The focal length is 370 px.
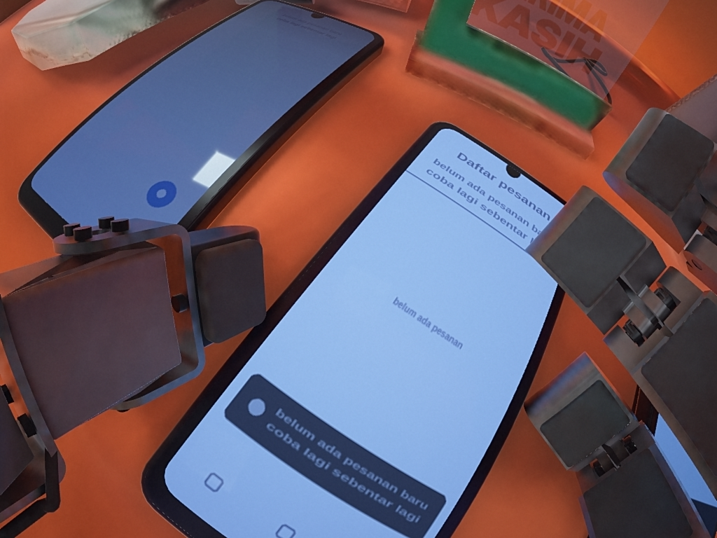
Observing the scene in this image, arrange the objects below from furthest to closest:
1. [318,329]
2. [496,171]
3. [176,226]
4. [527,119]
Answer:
1. [527,119]
2. [496,171]
3. [318,329]
4. [176,226]

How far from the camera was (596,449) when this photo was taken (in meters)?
0.08

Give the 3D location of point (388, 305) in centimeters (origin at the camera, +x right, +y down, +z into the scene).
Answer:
(0.8, 1.0, 10.0)

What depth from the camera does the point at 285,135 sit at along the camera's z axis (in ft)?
0.41

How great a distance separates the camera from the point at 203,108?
121 mm

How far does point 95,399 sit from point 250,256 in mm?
46

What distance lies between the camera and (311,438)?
8.2 cm

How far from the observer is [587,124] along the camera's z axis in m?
0.16

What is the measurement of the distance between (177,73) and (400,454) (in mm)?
164

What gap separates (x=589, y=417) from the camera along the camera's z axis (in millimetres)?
79

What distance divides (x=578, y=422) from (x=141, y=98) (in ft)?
0.62

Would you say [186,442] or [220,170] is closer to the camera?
[186,442]

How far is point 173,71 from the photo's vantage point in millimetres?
129

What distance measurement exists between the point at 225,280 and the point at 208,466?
0.05 m

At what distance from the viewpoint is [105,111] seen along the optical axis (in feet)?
0.38

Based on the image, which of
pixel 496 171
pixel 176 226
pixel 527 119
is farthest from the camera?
pixel 527 119

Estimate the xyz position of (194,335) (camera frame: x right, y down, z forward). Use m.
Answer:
(-0.036, 0.015, 0.074)

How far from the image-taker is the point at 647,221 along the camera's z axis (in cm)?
7.8

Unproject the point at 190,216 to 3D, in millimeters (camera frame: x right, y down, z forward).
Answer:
(-51, -16, 103)

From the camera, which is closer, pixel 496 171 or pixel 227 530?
pixel 227 530

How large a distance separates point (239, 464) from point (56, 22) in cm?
20.0
